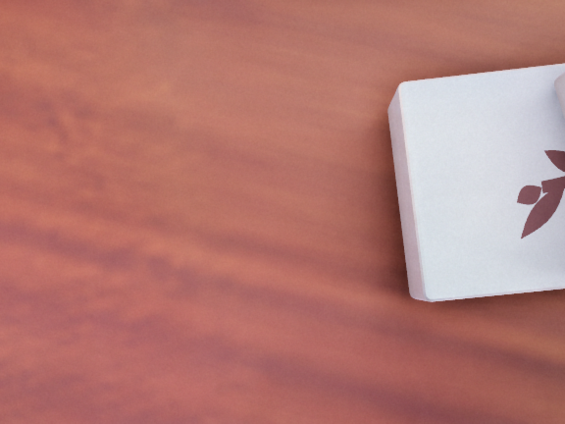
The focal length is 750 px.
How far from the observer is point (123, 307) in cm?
11.8

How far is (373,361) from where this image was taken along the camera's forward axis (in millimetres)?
116

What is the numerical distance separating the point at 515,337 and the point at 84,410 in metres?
0.067

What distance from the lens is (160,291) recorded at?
11.8 centimetres

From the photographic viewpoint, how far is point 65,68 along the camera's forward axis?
122mm

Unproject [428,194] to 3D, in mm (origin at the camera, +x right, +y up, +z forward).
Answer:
(20, 2, 103)

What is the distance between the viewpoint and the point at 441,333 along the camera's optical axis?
11.6cm

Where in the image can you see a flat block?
(482, 132)

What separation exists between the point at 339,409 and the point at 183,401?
2.4 cm

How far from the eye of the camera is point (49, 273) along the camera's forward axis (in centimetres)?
11.9

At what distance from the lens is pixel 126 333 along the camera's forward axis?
0.386 ft

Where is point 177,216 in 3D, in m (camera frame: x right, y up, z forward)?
(-0.017, -0.001, 0.119)

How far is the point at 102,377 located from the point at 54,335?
0.010 metres

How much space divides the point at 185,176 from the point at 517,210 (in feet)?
0.166

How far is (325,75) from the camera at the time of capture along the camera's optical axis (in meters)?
0.120
